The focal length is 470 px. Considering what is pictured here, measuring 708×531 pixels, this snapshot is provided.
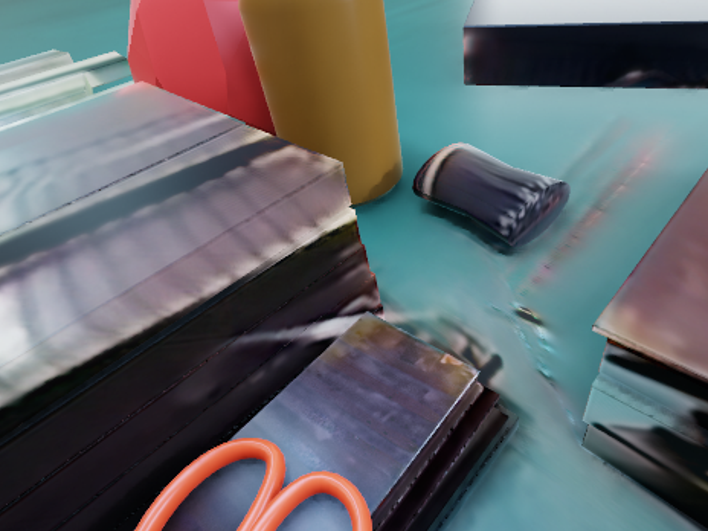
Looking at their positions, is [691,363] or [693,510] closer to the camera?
[691,363]

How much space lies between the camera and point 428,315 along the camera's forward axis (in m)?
0.261

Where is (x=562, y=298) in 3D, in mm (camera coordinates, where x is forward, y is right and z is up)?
(252, 118, -19)

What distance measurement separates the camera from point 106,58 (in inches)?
27.62

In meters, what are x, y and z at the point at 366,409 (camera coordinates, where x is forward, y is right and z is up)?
(0.189, 0.006, -0.058)

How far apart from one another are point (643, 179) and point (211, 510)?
0.337 meters

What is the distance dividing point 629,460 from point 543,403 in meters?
0.044

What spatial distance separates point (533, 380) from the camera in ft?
0.712

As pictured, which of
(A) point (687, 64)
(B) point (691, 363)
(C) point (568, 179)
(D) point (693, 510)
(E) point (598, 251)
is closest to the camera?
(B) point (691, 363)

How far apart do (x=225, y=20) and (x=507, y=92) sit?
277 millimetres

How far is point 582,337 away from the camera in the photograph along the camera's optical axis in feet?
0.754

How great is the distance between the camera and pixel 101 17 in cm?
105.5

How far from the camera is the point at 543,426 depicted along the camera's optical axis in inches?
7.84

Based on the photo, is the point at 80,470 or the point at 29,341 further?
the point at 80,470

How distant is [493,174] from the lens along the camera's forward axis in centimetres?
29.7

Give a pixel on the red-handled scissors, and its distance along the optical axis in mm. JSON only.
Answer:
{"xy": [267, 519], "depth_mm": 155}

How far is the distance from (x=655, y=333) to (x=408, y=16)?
0.741m

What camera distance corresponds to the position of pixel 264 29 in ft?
0.917
